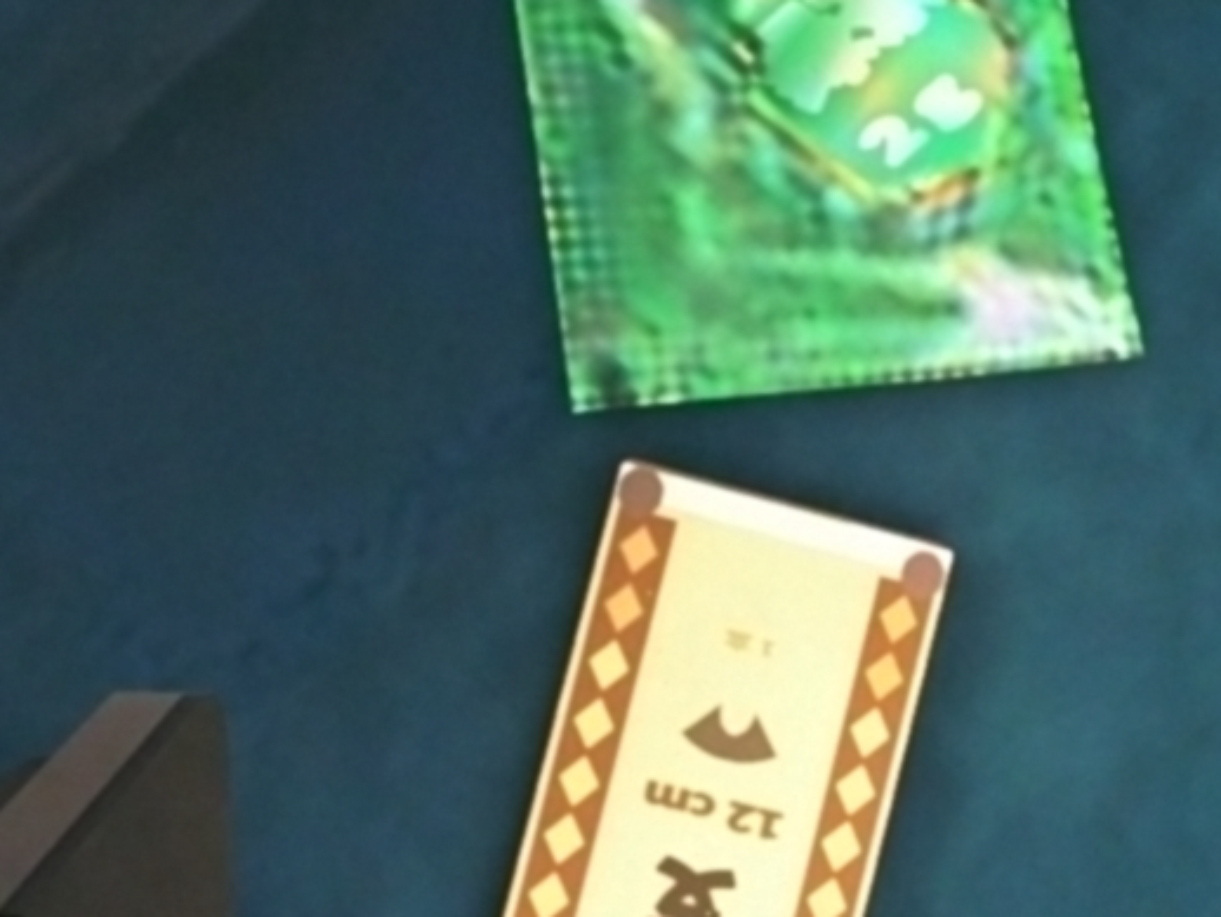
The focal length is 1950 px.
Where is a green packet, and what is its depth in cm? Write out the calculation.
Pixel: (835, 53)
Opposite edges: (540, 160), (1086, 104)
Size in pixels = sqrt((1086 - 540)**2 + (160 - 104)**2) = 549 px
Actual size ~ 9.4 cm
Depth = focal length * actual size / size in pixels = 1950 * 9.4 / 549 = 33.4 cm
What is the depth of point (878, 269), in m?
0.331
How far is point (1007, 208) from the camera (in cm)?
33.4
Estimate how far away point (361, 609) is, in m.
0.327
